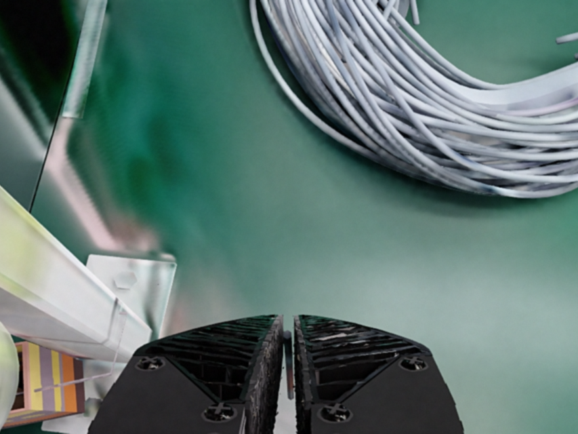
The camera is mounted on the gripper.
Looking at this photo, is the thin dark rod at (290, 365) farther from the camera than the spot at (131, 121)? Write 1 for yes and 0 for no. 0
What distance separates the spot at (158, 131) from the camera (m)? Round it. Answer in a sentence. Looking through the camera, the spot at (158, 131) is about 0.54m away.
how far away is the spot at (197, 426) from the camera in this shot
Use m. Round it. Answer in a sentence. The z-distance from the camera to the spot at (197, 426) is 0.09m.
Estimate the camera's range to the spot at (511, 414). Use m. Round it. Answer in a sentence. The z-distance from the camera to the spot at (511, 414) is 0.47m.
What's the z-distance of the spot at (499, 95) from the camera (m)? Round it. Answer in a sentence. The spot at (499, 95) is at a depth of 0.48m.
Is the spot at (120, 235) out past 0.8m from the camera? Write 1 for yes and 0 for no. 0
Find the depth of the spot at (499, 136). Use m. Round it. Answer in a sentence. The scene depth at the spot at (499, 136) is 0.46m.
